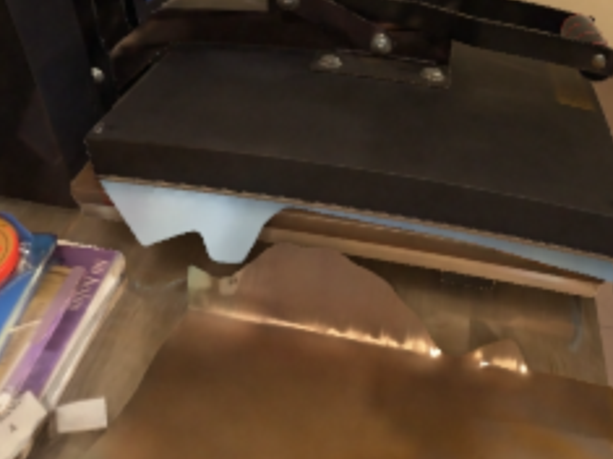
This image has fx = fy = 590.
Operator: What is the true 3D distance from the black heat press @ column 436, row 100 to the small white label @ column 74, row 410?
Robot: 0.337 meters
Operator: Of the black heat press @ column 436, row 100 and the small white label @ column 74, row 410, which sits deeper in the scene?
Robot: the black heat press
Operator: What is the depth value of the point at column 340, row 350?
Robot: 0.393 meters
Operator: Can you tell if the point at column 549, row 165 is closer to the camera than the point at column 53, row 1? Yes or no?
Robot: yes
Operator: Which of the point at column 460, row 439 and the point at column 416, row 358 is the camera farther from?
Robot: the point at column 416, row 358
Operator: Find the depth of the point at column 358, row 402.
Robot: 0.359 meters
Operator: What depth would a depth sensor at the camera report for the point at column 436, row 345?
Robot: 0.402 meters
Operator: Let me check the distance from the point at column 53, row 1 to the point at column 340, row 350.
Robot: 0.366 meters
